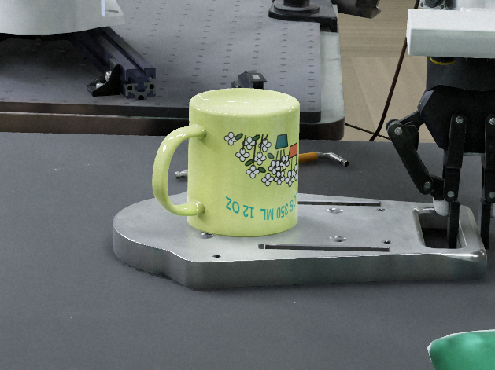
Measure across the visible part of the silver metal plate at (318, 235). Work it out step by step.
Real size ≈ 27.9 cm
Edges: (112, 245), (479, 234)
Apparent size = √((479 − 112)² + (245 − 234)²) = 367 px
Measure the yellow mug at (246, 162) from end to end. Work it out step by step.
Real size ≈ 11.1 cm
Edges: (154, 161), (298, 164)
Apparent size = √((298 − 154)² + (164 − 161)²) = 144 px
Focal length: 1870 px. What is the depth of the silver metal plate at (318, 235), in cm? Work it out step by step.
Depth = focal length × real size / apparent size = 1870 × 27.9 / 367 = 142.2 cm
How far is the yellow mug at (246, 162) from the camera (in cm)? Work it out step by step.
Depth = focal length × real size / apparent size = 1870 × 11.1 / 144 = 144.1 cm
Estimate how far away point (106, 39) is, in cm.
196.4
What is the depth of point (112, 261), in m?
1.409
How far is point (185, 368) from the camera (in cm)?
120.8
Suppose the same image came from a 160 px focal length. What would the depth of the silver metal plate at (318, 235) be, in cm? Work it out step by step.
Depth = focal length × real size / apparent size = 160 × 27.9 / 367 = 12.2 cm
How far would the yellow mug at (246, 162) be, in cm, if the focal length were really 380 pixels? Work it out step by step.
Depth = focal length × real size / apparent size = 380 × 11.1 / 144 = 29.3 cm
